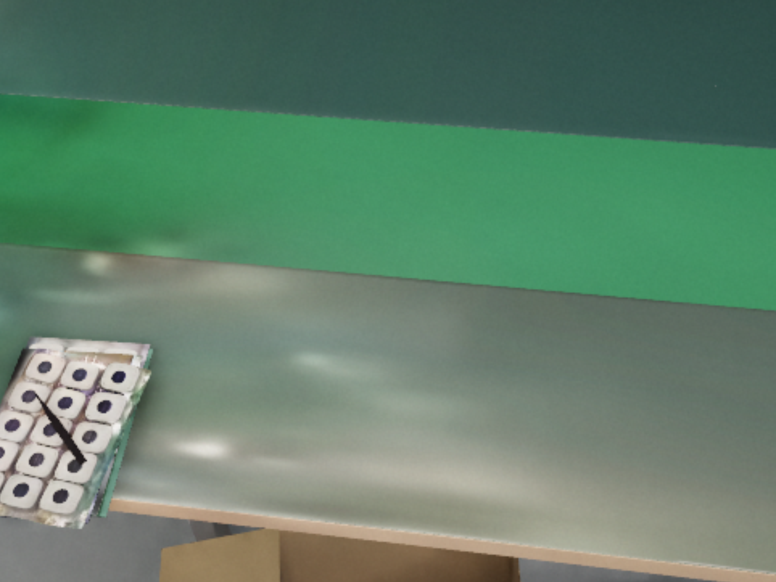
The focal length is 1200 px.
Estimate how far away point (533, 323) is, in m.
1.541
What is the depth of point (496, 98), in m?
1.825
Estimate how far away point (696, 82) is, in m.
1.828
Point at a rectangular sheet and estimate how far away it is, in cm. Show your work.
Pixel: (28, 484)
Endpoints: (17, 517), (86, 352)
Size in pixels = sqrt((86 - 17)**2 + (517 - 352)**2) = 179 px
Actual size ~ 21.9 cm
Depth = focal length * actual size / size in pixels = 1200 * 21.9 / 179 = 146.8 cm
